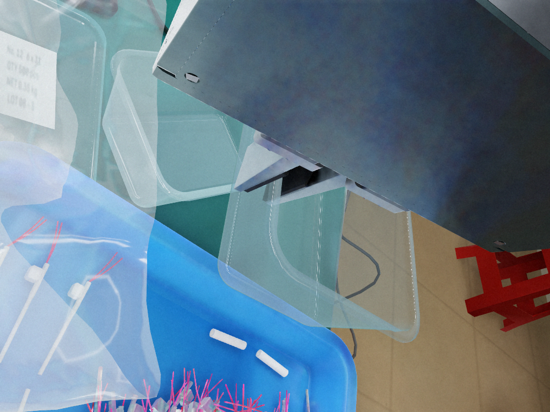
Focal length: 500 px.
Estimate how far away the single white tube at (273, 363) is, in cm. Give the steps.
Actual span ~ 3.2 cm
Endpoints: (257, 351), (287, 374)
Span in pixels = sqrt((287 - 257)**2 + (374 - 351)**2) = 38 px
Distance = focal length * actual span / span in pixels = 500 * 3.2 / 38 = 42.1 cm
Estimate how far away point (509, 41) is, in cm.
9.5
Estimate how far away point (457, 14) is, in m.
0.092
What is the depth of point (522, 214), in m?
0.162
